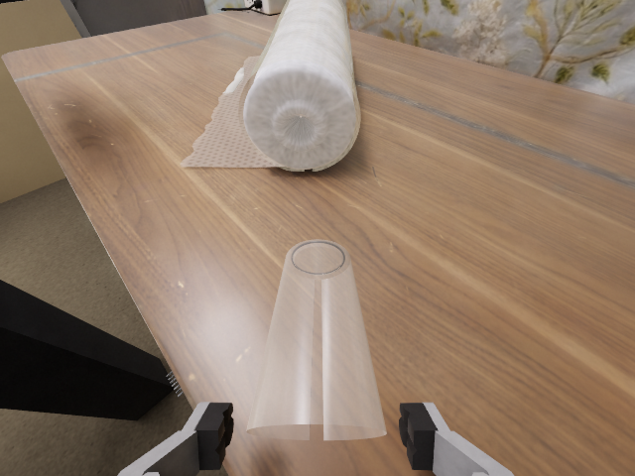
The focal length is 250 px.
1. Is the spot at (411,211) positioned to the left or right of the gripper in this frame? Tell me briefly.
Right, no doubt.
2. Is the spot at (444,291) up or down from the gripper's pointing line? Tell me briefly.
The gripper should go up.
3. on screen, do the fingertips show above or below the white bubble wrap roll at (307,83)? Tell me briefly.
In the image, the fingertips are below the white bubble wrap roll at (307,83).
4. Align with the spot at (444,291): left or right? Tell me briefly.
Should be right.
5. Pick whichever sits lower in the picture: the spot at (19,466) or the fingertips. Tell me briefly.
In the picture, the spot at (19,466) appears lower than the fingertips.
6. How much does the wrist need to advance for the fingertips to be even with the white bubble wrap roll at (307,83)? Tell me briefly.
14.0 cm in the pointing direction.
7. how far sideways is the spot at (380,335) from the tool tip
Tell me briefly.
It comes to 4.8 cm right.
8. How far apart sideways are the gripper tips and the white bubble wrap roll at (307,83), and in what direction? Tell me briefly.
Something like 0.9 cm left.
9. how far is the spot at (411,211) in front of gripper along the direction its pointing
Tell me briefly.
Roughly 16.4 cm ahead of the tips.
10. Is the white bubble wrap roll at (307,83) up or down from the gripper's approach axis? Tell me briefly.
Go up.
